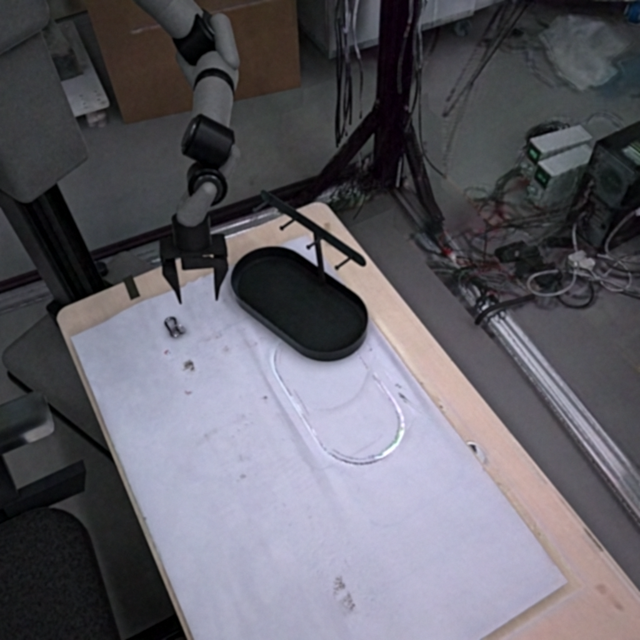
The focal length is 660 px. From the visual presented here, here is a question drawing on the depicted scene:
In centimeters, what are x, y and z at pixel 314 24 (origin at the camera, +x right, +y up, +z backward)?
(-2.1, 115.9, -258.3)

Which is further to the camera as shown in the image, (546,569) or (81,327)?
(81,327)

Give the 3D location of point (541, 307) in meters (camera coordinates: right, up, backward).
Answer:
(0.678, 0.039, -2.017)

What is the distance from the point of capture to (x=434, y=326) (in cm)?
198.7

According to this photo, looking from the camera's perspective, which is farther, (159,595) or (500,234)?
(500,234)

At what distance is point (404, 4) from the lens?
1.80 m

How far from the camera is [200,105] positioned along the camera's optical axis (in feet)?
3.20

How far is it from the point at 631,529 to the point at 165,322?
4.045 ft

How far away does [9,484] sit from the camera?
1216mm

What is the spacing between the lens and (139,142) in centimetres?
251.6

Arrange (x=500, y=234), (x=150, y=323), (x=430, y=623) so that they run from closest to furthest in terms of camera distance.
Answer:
(x=430, y=623), (x=150, y=323), (x=500, y=234)

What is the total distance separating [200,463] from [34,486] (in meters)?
0.42

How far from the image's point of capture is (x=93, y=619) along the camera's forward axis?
3.696ft

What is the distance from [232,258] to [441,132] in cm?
143.7

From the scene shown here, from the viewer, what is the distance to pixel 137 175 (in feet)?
7.90

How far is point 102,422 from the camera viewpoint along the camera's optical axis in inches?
45.10

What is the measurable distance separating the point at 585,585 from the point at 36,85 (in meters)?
1.17

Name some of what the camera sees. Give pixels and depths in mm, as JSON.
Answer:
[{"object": "black peg stand", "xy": [285, 301], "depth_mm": 1255}]
